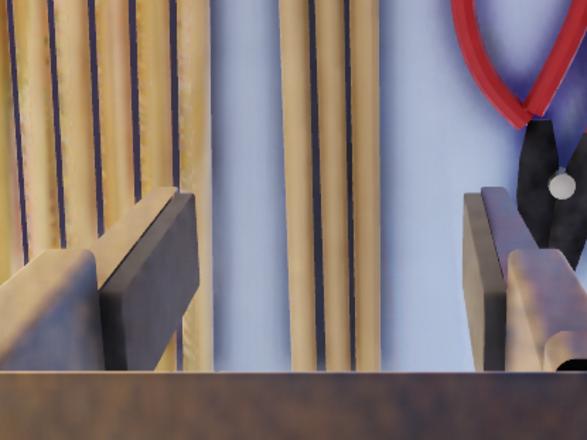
1. Which way, up or down in its own camera frame, should the end effector shift to point directly at the spot at pixel <583, 9>?
up
2. Determine the left-right offset of the tan stick @ <111, 143> from the fingertips. Measure in centimetres.
7.4 centimeters to the left
3. In this wrist-cam shot, is the red handled scissors @ <569, 193> on the left or the right side of the fingers?
right
4. up or down in the picture so the gripper points at the spot at pixel <357, 29>
up
5. What is the remaining forward travel for the fingers to reach the tan stick @ <111, 143>? Measure in centimetres.
12.2 centimeters
6. how far forward along the approach axis is the red handled scissors @ <569, 193> relative to the finger tips
Measure in centimetres.
12.3 centimeters
7. The spot at pixel <583, 9> — how far ahead of the fingertips along the approach axis? Measure in centimetres.
12.3 centimeters
